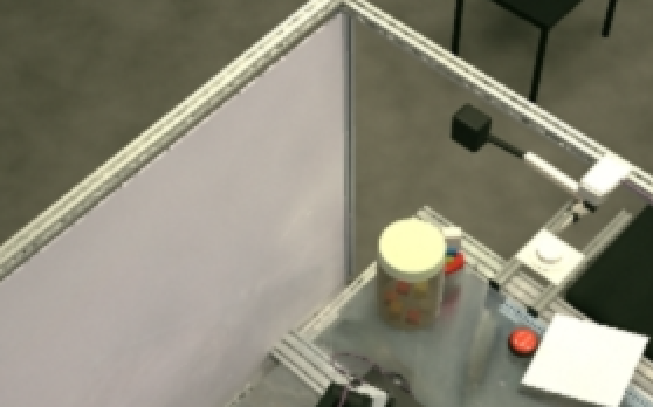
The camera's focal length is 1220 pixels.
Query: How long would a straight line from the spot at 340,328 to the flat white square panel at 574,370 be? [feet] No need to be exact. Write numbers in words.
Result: Two feet.
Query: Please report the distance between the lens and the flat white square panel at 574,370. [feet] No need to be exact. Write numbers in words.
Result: Ten feet.
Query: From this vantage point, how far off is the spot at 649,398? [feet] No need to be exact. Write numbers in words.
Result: Nine feet.
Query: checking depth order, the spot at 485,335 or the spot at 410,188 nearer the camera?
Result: The spot at 485,335.
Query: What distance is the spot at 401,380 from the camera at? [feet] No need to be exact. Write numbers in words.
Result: Ten feet.
